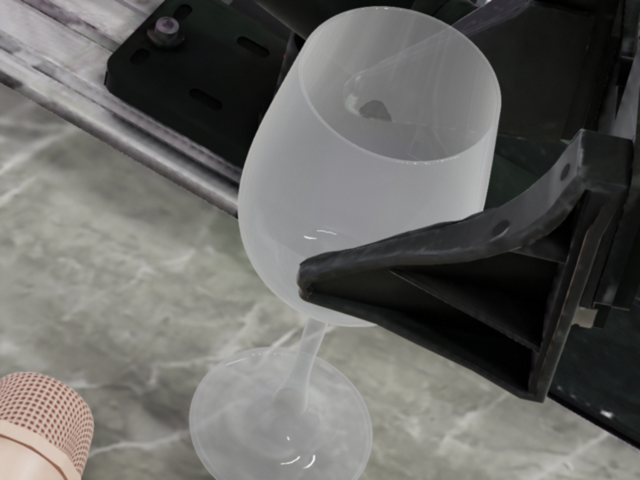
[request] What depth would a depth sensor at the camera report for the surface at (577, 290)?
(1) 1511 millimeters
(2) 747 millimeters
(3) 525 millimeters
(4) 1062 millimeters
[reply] (3)
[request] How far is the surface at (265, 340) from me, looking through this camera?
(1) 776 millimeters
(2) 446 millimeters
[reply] (1)
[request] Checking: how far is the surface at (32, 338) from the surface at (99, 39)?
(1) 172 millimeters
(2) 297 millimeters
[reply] (1)
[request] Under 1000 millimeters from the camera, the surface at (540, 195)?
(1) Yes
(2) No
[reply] (1)
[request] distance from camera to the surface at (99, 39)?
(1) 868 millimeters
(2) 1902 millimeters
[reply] (1)
